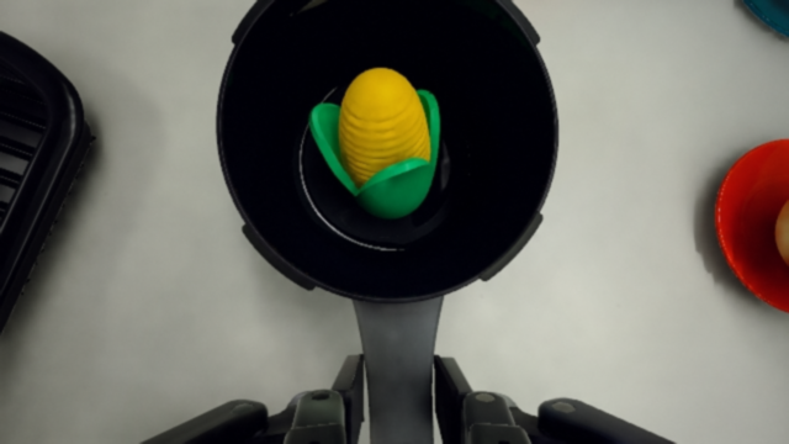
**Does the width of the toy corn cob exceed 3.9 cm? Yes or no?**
Yes.

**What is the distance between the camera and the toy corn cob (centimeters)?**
11.1

